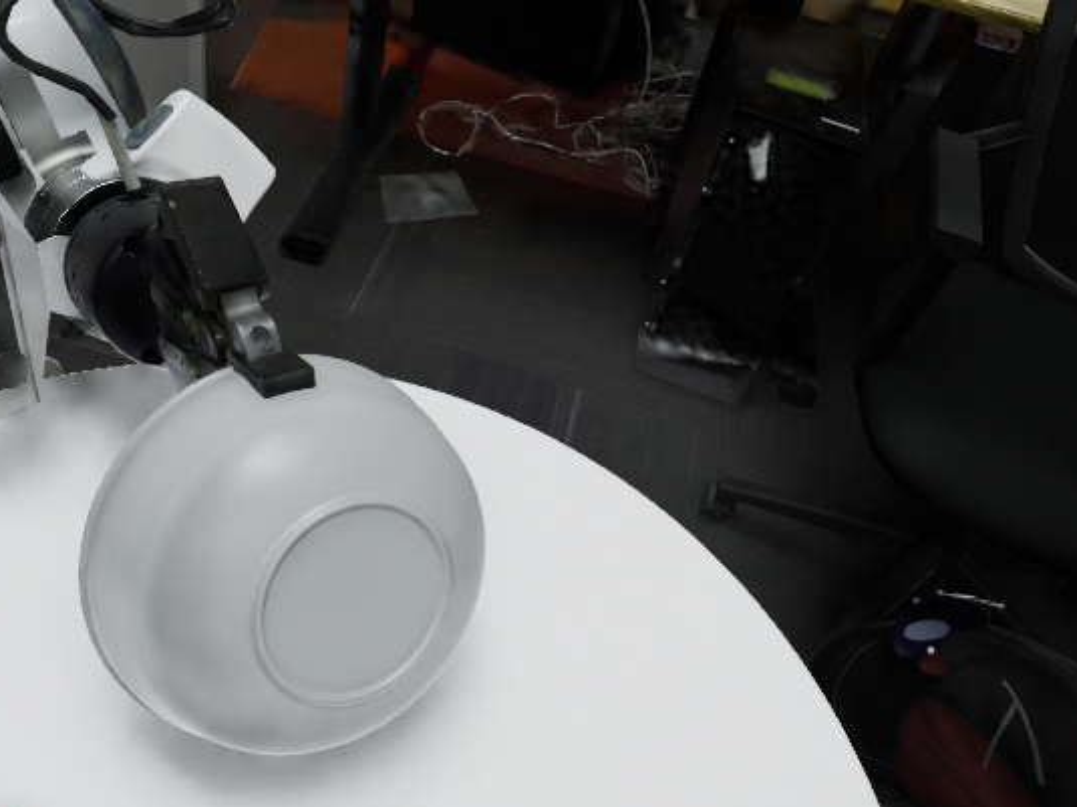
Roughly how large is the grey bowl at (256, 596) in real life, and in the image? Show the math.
Actual span ≈ 15.5 cm
Opposite edges: (138, 702), (426, 414)
Span in pixels = √((426 - 138)² + (702 - 414)²) = 407 px
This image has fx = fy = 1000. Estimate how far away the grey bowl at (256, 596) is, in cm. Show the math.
Distance from the camera = focal length × actual span / span in pixels = 1000 × 15.5 / 407 = 38.1 cm
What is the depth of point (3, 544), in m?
0.489
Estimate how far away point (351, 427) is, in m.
0.379
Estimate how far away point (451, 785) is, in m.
0.453
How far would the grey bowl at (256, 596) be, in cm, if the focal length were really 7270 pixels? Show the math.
Distance from the camera = focal length × actual span / span in pixels = 7270 × 15.5 / 407 = 276.9 cm
